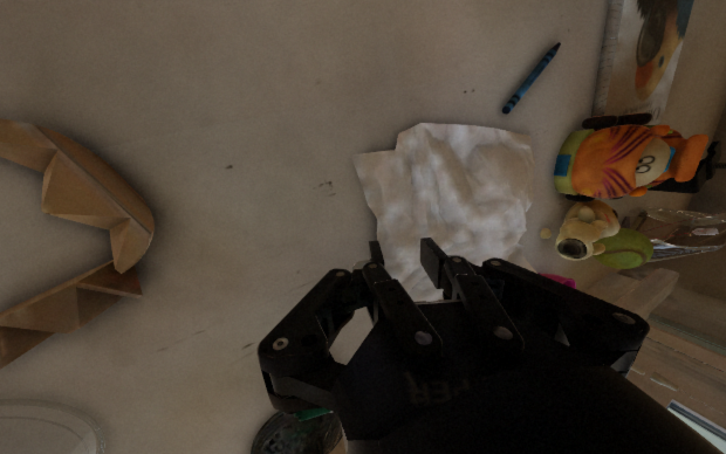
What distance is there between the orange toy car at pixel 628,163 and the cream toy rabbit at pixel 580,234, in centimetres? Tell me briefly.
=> Around 8cm.
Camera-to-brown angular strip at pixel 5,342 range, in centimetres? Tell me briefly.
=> Estimated at 10cm.
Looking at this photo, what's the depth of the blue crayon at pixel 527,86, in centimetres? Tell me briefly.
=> Close to 21cm.
